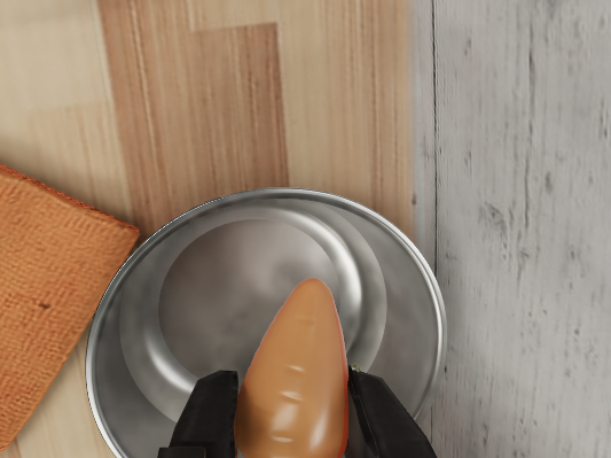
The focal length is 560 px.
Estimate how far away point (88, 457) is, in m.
0.237
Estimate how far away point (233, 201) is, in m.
0.165
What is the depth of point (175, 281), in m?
0.219
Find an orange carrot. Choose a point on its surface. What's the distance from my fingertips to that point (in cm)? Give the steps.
Where the fingertips would meet: at (289, 401), depth ≈ 16.4 cm
Orange carrot: at (283, 383), depth ≈ 14.7 cm
Ahead = object depth − fingertip depth = 14.7 − 16.4 = -1.7 cm
Right of the fingertips ≈ -0.3 cm
Down from the fingertips ≈ -1.0 cm
Straight-line distance = √(ahead² + right² + down²) = √((-1.7)² + (-0.3)² + (-1.0)²) = 2.0 cm
